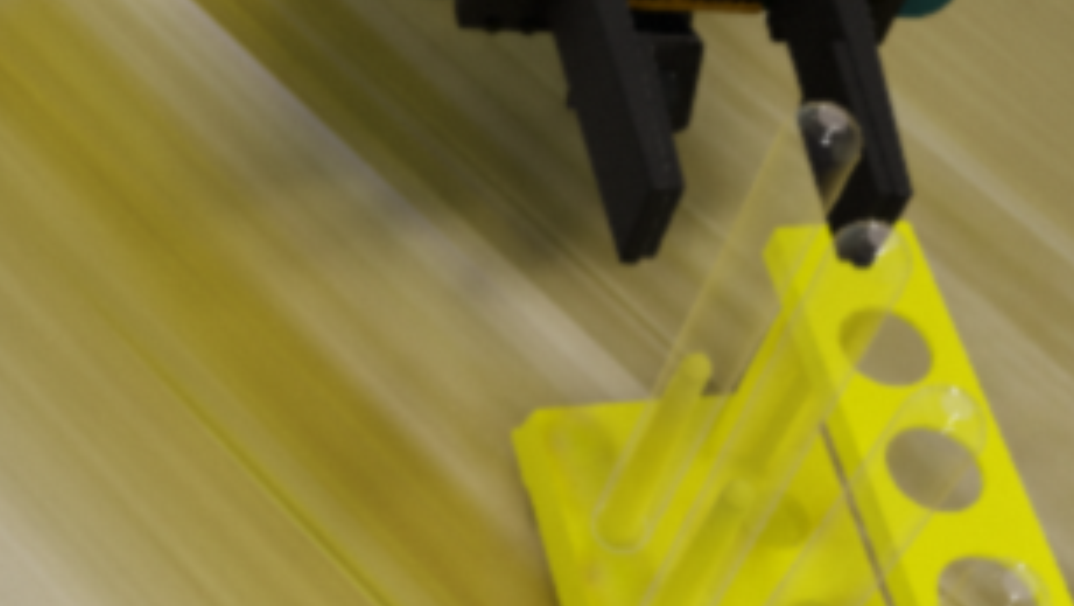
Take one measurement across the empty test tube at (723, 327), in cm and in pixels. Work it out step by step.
Real size ≈ 1.4 cm
Endpoints: (692, 311), (755, 345)
Size in pixels = √((755 − 692)² + (345 − 311)²) = 72 px
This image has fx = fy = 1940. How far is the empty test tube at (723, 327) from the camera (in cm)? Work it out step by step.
Depth = focal length × real size / size in pixels = 1940 × 1.4 / 72 = 37.7 cm
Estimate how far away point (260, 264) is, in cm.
51.7
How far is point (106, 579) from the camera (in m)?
0.457
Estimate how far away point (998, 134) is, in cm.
59.9
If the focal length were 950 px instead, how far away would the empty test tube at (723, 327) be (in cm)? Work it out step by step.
Depth = focal length × real size / size in pixels = 950 × 1.4 / 72 = 18.5 cm
